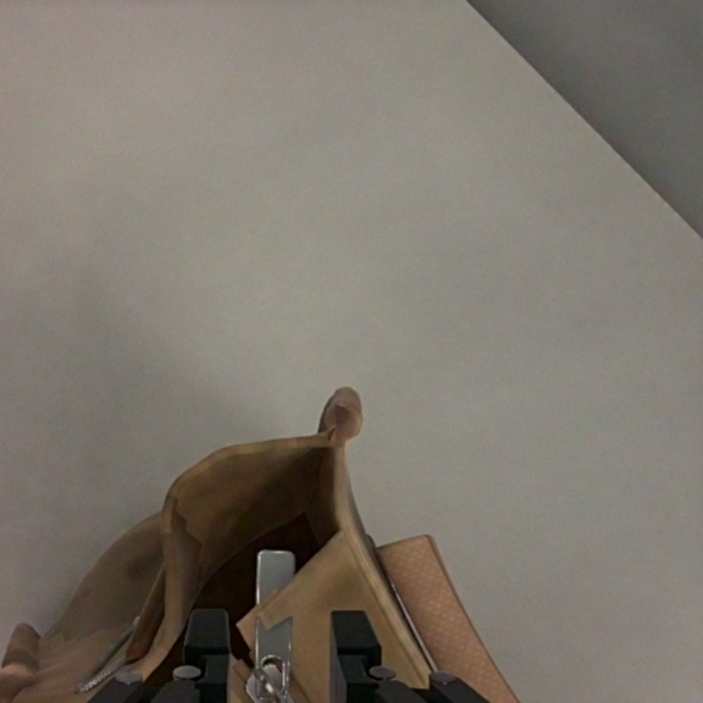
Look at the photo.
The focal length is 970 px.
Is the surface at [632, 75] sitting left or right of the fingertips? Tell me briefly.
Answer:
Right, that's it.
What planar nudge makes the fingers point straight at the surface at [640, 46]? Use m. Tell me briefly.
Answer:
Approximately 0.180 m right and 0.178 m up.
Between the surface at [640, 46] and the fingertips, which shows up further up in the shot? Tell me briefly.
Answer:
In the shot, the surface at [640, 46] appears further up.
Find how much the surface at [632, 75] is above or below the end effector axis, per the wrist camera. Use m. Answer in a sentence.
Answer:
That's 0.168 m up, gripper frame.
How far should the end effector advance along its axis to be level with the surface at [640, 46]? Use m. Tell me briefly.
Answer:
Close to 0.274 m.
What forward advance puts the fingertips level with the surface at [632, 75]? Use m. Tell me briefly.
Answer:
Approx. 0.291 m.
